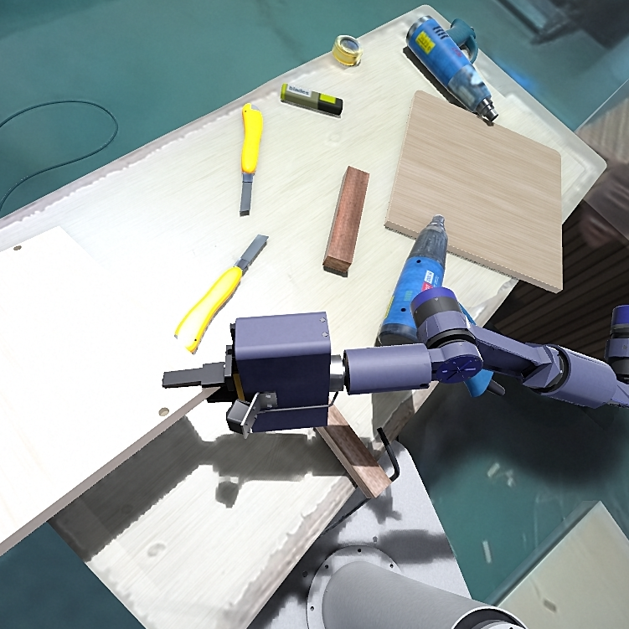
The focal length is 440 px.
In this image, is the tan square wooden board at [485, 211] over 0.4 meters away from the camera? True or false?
True
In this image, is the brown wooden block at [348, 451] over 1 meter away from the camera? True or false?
False
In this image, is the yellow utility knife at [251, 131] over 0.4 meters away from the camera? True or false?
True
